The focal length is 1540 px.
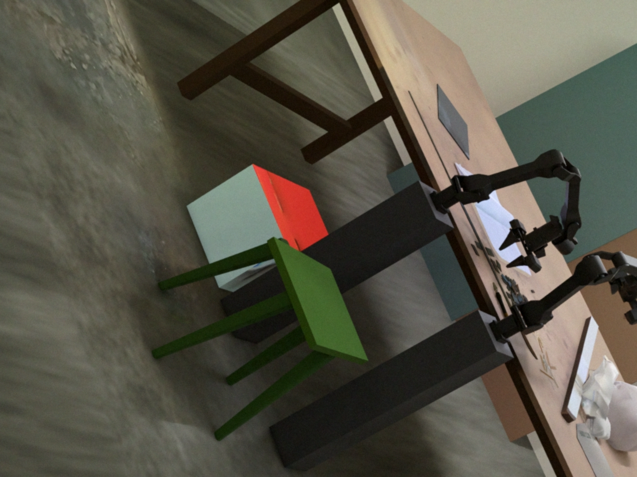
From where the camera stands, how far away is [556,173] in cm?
468.0

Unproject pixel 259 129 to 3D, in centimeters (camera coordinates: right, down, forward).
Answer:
(-23.7, -43.6, 615.3)

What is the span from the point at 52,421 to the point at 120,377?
0.421 metres

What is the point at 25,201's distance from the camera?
421.9cm

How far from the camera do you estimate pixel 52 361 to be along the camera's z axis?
390.9 centimetres

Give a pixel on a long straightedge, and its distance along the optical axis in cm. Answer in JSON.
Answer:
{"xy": [582, 368], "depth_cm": 515.9}

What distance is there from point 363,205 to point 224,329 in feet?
8.214

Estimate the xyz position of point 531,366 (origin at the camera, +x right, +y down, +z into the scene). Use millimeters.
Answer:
(653, 394, 4723)

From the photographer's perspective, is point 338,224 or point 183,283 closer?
point 183,283

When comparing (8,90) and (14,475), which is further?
(8,90)

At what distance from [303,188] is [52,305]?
1.499 metres

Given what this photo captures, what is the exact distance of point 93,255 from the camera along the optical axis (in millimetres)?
4399

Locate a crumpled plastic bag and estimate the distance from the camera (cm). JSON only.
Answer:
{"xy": [602, 381], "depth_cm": 494.2}

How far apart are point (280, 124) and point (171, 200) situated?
1.440 metres

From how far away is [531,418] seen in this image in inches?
186.97

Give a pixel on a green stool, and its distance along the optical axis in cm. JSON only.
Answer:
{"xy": [329, 339], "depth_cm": 441.2}

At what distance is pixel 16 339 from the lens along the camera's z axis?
150.37 inches

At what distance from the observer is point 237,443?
4557mm

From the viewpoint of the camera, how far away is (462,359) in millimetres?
4539
